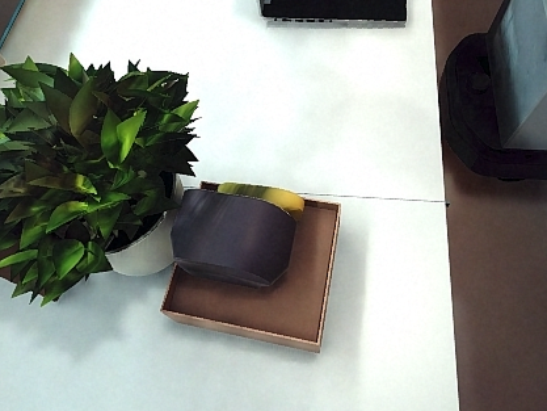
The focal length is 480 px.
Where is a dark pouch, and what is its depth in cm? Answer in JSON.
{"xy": [223, 244], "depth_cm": 45.8}
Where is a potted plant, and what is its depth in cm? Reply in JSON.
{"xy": [121, 194], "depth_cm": 40.9}
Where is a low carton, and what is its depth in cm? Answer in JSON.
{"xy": [304, 343], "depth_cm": 47.2}
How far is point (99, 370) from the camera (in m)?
0.531
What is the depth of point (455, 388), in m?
0.495
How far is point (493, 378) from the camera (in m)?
1.148
